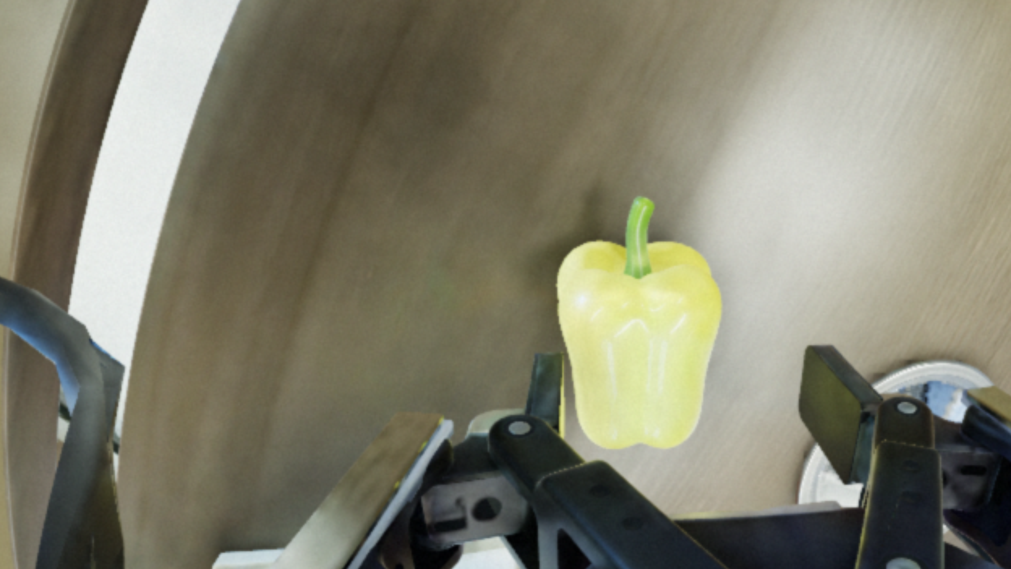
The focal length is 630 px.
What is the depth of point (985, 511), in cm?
10.8
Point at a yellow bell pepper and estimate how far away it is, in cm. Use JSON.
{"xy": [660, 310], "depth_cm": 15.4}
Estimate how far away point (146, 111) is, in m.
0.84
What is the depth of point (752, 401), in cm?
21.0
